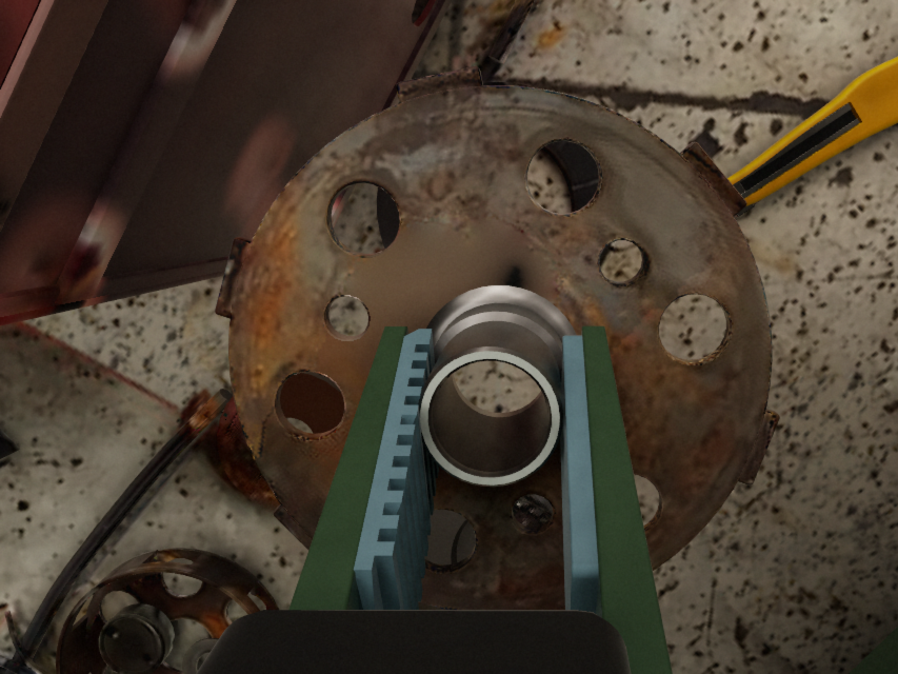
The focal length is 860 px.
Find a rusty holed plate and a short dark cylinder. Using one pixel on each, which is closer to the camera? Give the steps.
Rusty holed plate: at (456, 191), depth ≈ 14.2 cm
Short dark cylinder: at (126, 653), depth ≈ 41.4 cm
Depths: 14.2 < 41.4
Closer: rusty holed plate
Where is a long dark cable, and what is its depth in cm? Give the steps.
Location: (190, 429)
Edge pixels: (22, 647), (219, 389)
Size in the image = √((219 − 22)² + (647 − 389)²) = 325 px
Physical size ≈ 16.1 cm
Distance from the camera = focal length × physical size ÷ size in the image = 860 × 16.1 ÷ 325 = 42.6 cm
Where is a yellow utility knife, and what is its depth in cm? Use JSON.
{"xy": [865, 111], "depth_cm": 37.9}
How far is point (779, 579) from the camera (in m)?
0.42
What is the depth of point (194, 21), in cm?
17.1
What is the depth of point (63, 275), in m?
0.18
